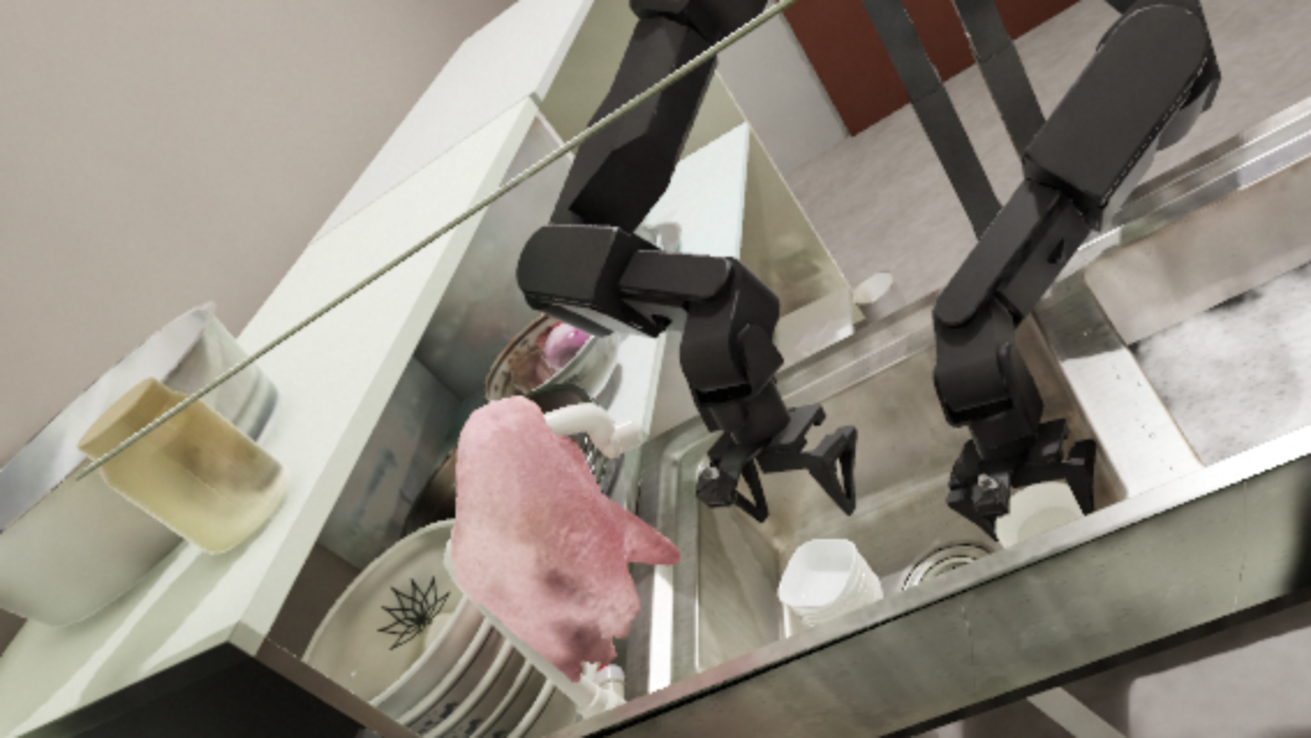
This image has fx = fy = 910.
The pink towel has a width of 0.118 metres.
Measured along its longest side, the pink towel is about 0.180 metres.
